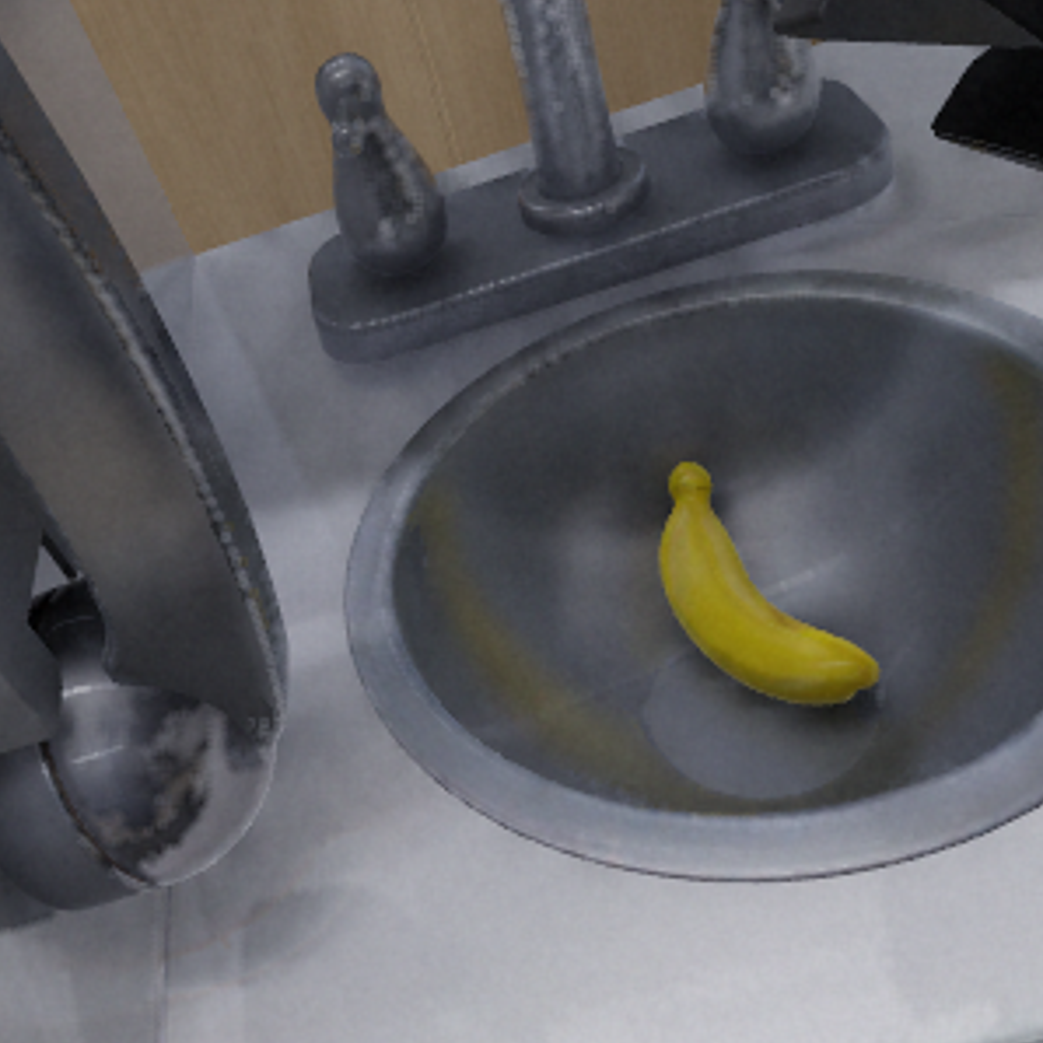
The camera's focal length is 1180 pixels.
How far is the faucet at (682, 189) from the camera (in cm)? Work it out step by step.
True size ~ 15.1 cm
Edge pixels: (311, 309), (884, 124)
Size in pixels = sqrt((884 - 311)**2 + (309 - 124)**2) = 602 px
Depth = focal length * true size / size in pixels = 1180 * 15.1 / 602 = 29.6 cm
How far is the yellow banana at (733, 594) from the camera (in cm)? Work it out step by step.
True size ~ 5.8 cm
Edge pixels: (668, 521), (830, 703)
Size in pixels = sqrt((830 - 668)**2 + (703 - 521)**2) = 244 px
Depth = focal length * true size / size in pixels = 1180 * 5.8 / 244 = 28.0 cm
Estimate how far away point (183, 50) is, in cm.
76.9
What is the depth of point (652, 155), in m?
0.32
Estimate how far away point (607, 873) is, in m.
0.19
